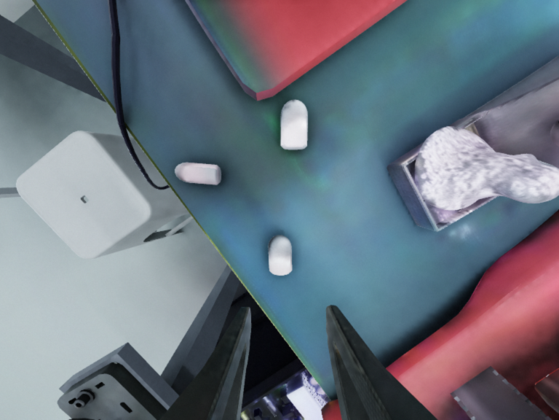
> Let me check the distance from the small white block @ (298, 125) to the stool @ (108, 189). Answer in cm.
58 cm
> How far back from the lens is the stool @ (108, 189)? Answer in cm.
45 cm
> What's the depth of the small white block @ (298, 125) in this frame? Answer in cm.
12 cm
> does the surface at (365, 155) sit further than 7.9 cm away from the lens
yes
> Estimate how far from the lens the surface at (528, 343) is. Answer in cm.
15 cm
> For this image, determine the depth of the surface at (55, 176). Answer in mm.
439 mm
